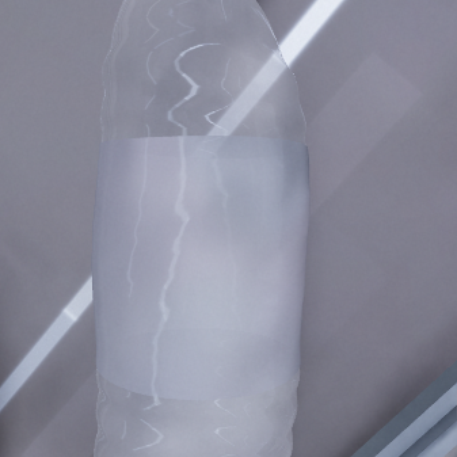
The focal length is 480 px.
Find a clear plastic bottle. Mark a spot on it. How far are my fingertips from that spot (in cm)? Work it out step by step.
Where the fingertips would meet: pixel (207, 335), depth ≈ 12.4 cm
Clear plastic bottle: pixel (223, 330), depth ≈ 12.5 cm
Forward = object depth - fingertip depth = 12.5 - 12.4 = 0.1 cm
Right of the fingertips ≈ 0.4 cm
Down from the fingertips ≈ -0.1 cm
Straight-line distance = √(forward² + right² + down²) = √(0.1² + 0.4² + (-0.1)²) = 0.4 cm
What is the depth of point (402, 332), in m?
0.17
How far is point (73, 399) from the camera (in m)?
0.20
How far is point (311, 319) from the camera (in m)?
0.18
